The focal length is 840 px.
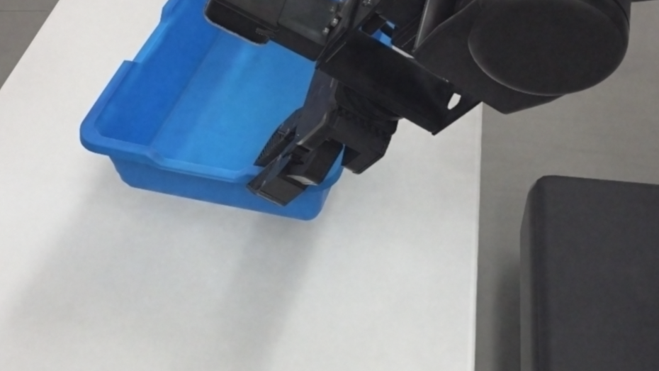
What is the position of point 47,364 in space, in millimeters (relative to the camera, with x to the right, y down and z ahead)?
(-259, 165, 778)

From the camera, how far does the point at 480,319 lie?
5.639 feet

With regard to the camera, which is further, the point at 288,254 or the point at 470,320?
the point at 288,254

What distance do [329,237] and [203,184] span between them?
7.16 inches

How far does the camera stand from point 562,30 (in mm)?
382

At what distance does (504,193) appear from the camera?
196.7 cm

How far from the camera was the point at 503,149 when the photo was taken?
2.07 metres

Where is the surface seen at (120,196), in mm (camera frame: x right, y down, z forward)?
(-229, 12, 926)

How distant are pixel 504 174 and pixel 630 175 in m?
0.30

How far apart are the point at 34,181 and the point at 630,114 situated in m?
1.65

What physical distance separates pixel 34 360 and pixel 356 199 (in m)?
0.36

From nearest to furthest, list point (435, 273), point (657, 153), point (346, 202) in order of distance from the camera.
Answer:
point (435, 273) → point (346, 202) → point (657, 153)

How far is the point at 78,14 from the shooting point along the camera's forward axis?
1171 mm

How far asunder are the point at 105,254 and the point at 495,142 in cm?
138.8

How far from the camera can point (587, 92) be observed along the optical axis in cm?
222.1

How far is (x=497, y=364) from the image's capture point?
5.397 feet

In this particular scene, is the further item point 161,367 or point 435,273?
point 435,273

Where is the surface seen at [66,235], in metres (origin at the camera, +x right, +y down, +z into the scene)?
(-0.276, 0.052, 0.888)

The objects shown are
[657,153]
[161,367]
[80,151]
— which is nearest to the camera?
[161,367]

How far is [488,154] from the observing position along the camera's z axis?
205.9 cm

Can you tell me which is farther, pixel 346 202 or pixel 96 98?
pixel 96 98

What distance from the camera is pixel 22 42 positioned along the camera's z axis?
7.853 ft

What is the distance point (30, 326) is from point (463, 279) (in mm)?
424
